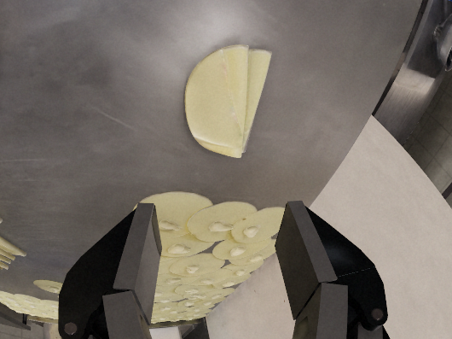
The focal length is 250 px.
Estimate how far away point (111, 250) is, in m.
0.07
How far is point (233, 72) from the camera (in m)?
0.15
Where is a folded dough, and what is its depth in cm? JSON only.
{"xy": [220, 105], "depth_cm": 15.8}
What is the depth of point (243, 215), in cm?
27.5
